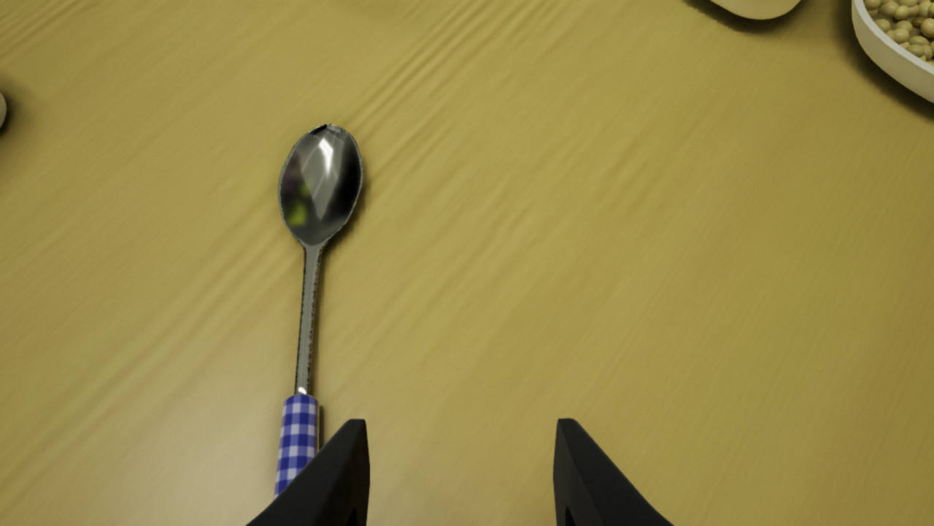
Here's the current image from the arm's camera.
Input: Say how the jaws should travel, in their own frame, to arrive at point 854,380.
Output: right 11.1 cm, then down 3.8 cm, then forward 6.5 cm
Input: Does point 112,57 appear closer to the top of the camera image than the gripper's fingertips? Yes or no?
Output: yes
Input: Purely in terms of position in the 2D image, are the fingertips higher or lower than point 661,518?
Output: higher
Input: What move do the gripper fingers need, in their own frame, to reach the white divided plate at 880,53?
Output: right 14.4 cm, then up 3.3 cm, then forward 15.4 cm
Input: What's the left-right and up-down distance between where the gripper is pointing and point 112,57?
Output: left 13.0 cm, then up 2.8 cm
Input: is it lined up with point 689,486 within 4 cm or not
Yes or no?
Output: no
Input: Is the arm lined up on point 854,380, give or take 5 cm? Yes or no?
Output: no
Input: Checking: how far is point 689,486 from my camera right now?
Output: 18.6 cm
